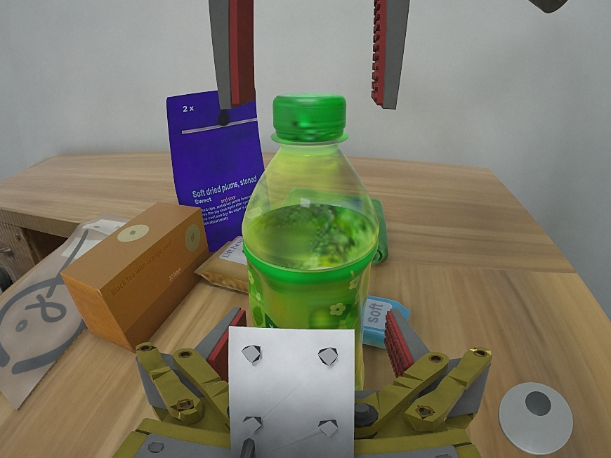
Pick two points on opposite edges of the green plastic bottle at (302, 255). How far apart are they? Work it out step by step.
Actual size ≈ 5.6 cm
Edge pixels: (243, 249), (371, 263)
Size in the image = √((371 - 243)² + (263 - 249)²) = 129 px
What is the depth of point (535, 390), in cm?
19.4
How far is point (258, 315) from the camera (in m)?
0.156
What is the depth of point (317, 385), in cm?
6.1
